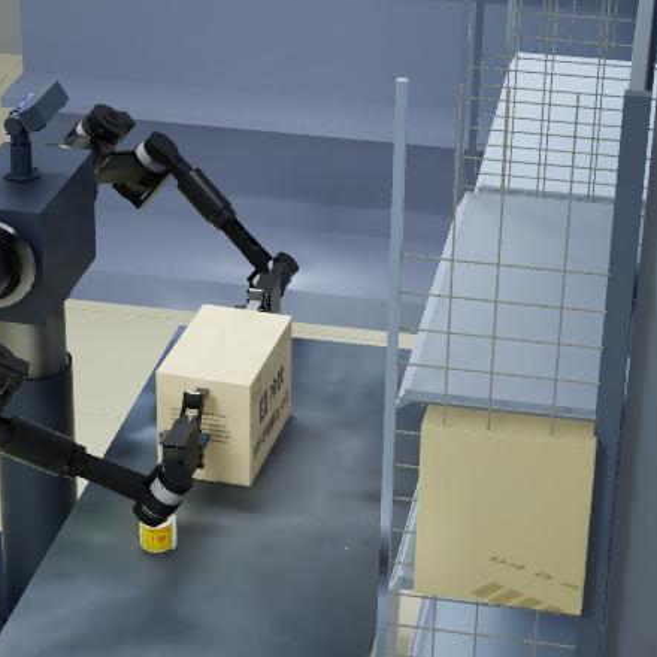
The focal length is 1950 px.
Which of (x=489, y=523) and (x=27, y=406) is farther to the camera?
(x=27, y=406)

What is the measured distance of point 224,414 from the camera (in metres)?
3.58

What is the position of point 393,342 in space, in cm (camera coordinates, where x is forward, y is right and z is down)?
(259.6, 8.6, 1.9)

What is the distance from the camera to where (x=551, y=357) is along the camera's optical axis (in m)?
2.75

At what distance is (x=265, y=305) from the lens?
12.699 ft

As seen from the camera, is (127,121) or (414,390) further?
(127,121)

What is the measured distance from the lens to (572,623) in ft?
10.58

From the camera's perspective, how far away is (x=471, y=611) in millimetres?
3249

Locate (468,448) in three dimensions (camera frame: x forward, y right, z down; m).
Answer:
(2.645, 0.189, 0.162)

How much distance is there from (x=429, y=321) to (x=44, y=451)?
71.3 cm

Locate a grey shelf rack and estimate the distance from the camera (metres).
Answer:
[539,63], 3.911 metres

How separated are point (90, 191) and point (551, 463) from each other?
141.3cm

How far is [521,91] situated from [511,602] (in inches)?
52.40

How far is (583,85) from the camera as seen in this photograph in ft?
12.47

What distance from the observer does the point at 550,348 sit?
9.109 ft

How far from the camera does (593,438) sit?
262.0 cm

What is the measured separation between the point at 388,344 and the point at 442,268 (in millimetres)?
430

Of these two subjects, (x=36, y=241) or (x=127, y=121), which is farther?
(x=127, y=121)
